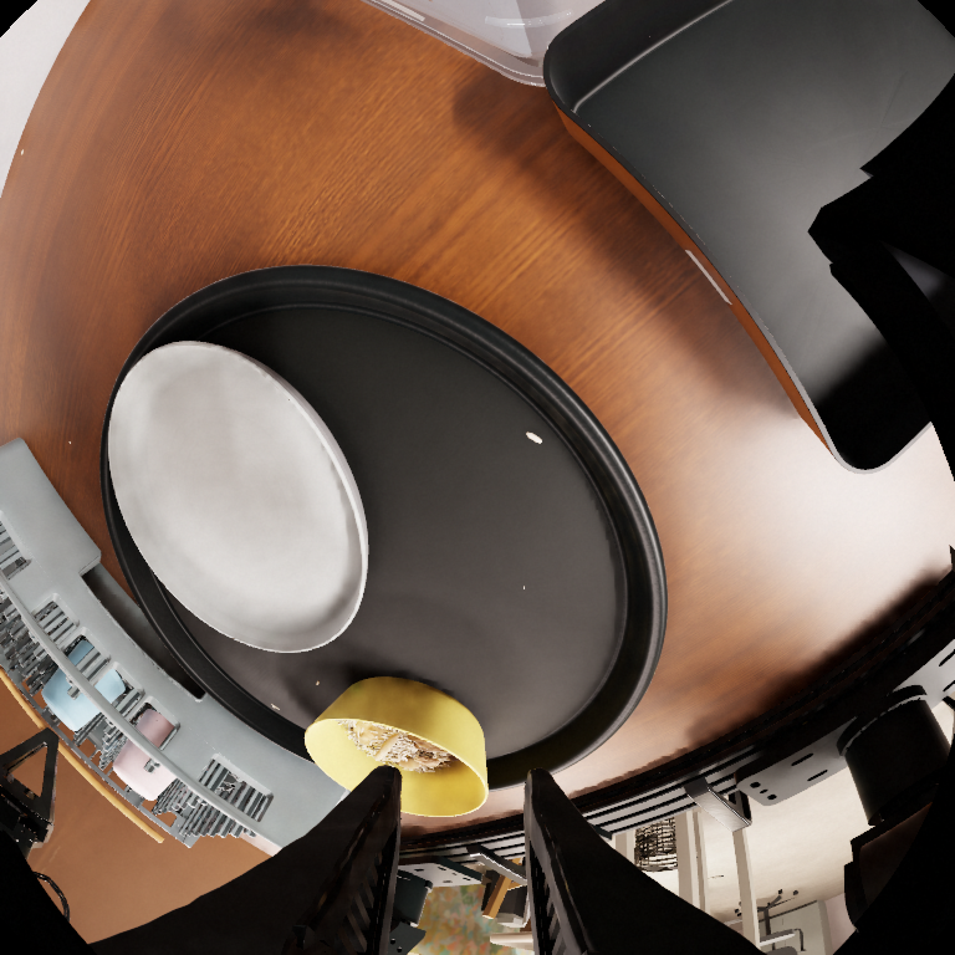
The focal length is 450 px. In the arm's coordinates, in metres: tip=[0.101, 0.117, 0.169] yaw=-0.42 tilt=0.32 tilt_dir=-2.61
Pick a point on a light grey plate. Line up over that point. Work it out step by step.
Light grey plate: at (200, 520)
Where the gripper would land: (522, 522)
Gap right in the image ≈ -0.192 m
Gap up in the image ≈ -0.021 m
Image right, in the arm's axes = (cos(yaw), sin(yaw)) = (cos(-0.42), sin(-0.42)) = (0.913, -0.408)
Image up, in the arm's axes = (-sin(yaw), cos(yaw)) = (0.408, 0.913)
Move = gap right × image right + gap up × image up = -0.192 × (0.913, -0.408) + (-0.021) × (0.408, 0.913) = (-0.184, 0.059) m
Target = tip + move = (0.101, 0.117) + (-0.184, 0.059) = (-0.083, 0.176) m
Distance to move = √((-0.184)² + 0.059²) = 0.193 m
Lined up before the move (within 0.02 m)? 0.193 ≥ 0.02, so no
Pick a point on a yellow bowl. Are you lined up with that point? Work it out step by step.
Yellow bowl: at (376, 706)
Where the gripper would land: (522, 522)
Gap right in the image ≈ -0.070 m
Gap up in the image ≈ -0.106 m
Image right, in the arm's axes = (cos(yaw), sin(yaw)) = (cos(-0.42), sin(-0.42)) = (0.913, -0.408)
Image up, in the arm's axes = (-sin(yaw), cos(yaw)) = (0.408, 0.913)
Move = gap right × image right + gap up × image up = -0.070 × (0.913, -0.408) + (-0.106) × (0.408, 0.913) = (-0.107, -0.068) m
Target = tip + move = (0.101, 0.117) + (-0.107, -0.068) = (-0.006, 0.049) m
Distance to move = √((-0.107)² + (-0.068)²) = 0.127 m
Lined up (within 0.02 m)? 0.127 ≥ 0.02, so no
